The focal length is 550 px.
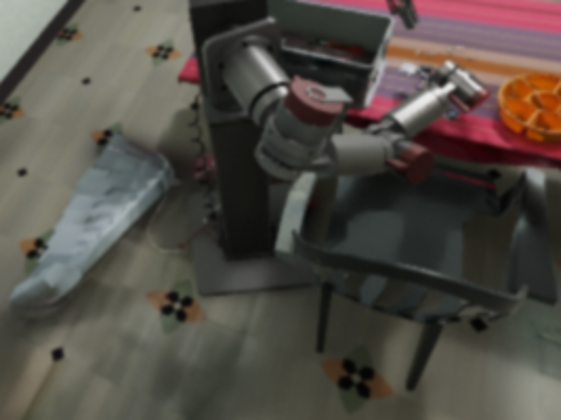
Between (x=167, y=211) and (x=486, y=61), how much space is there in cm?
123.9

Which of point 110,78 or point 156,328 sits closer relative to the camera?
point 156,328

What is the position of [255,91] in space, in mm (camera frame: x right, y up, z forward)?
(-46, 217, 1015)

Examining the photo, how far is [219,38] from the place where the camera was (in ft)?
3.42

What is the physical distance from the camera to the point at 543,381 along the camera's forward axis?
2.00 metres

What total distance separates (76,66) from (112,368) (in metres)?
1.57

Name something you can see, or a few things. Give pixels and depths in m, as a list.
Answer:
- orange divided tray [551,118]: 1.636 m

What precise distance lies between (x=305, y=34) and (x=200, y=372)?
1.16 metres

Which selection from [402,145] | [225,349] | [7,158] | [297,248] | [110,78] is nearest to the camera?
[402,145]

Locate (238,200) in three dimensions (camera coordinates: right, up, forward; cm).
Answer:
(-14.0, 3.3, 181.6)

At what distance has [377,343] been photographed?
6.656ft

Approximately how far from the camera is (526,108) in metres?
1.65

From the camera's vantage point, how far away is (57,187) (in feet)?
7.56

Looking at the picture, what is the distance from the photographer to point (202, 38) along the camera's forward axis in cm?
114.6

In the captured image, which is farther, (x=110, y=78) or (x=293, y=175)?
(x=110, y=78)

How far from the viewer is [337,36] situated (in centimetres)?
177.4

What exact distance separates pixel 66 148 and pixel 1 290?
708 millimetres

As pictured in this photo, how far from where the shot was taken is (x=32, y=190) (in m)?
2.30
